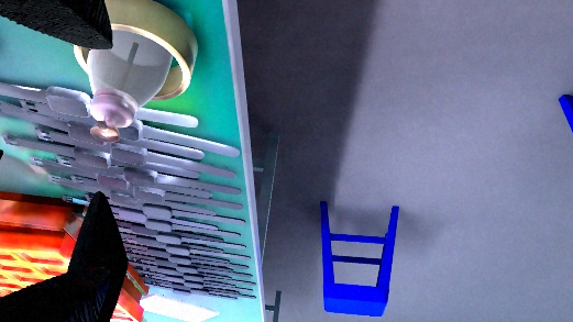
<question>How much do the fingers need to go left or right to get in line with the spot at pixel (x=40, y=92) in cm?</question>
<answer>Left: 22.3 centimeters</answer>
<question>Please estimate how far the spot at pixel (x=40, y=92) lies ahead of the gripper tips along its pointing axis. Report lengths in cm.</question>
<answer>29.1 centimeters</answer>
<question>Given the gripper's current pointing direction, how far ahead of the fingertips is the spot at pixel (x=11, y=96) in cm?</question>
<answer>29.8 centimeters</answer>
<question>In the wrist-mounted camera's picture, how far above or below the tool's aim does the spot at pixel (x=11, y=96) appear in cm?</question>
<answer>Up: 6.6 centimeters</answer>
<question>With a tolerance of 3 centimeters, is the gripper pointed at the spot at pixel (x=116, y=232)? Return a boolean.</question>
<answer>False</answer>
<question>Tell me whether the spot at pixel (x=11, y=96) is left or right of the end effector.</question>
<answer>Left</answer>
